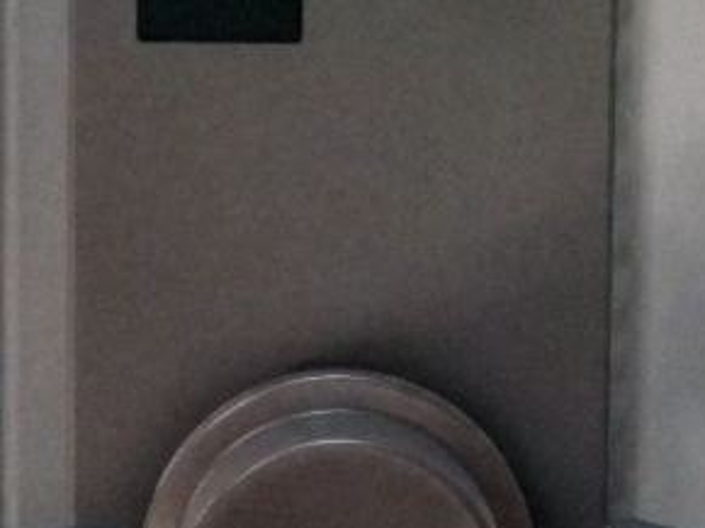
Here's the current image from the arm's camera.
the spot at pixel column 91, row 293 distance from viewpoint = 20 cm
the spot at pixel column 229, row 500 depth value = 18 cm
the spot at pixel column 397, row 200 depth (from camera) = 20 cm
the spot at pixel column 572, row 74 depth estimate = 20 cm
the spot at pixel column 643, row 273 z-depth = 21 cm
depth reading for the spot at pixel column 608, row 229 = 20 cm
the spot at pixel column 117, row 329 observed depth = 20 cm
